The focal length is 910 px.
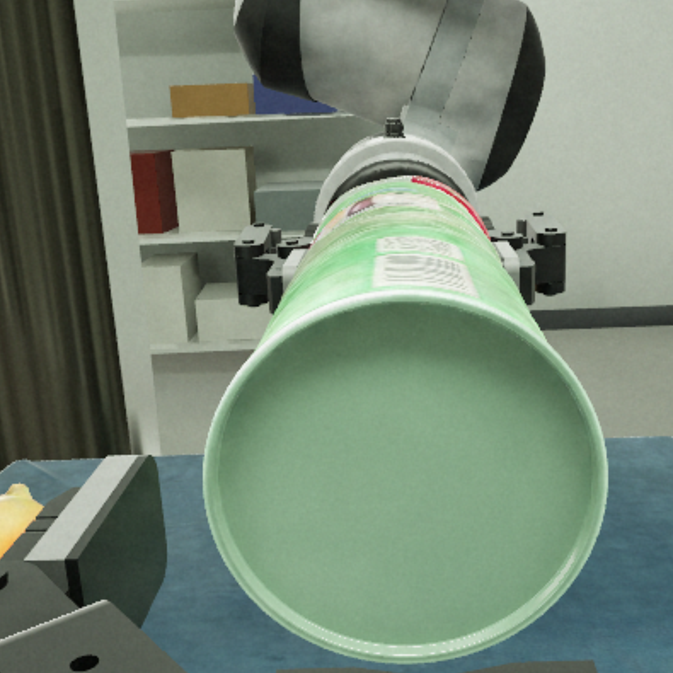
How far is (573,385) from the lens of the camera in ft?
0.484

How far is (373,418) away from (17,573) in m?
0.066

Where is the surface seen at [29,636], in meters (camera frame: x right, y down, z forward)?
(-0.028, 0.028, 0.085)

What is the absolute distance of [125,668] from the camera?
7.9 cm

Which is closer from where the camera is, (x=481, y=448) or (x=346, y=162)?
(x=481, y=448)

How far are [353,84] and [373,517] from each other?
1.314 ft

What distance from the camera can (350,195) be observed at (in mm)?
337

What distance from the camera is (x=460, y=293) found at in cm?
15.3

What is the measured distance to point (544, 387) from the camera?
0.495ft

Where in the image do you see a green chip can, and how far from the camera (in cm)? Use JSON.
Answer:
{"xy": [445, 532], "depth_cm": 15.9}

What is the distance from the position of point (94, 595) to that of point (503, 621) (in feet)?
0.258

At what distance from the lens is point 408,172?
421mm

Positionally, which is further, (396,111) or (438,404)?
(396,111)

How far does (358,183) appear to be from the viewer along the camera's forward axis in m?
0.424

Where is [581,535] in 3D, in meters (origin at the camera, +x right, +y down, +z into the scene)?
(0.043, 0.035, 0.157)

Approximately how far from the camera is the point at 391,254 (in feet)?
0.608

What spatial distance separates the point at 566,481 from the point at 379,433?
0.110 feet
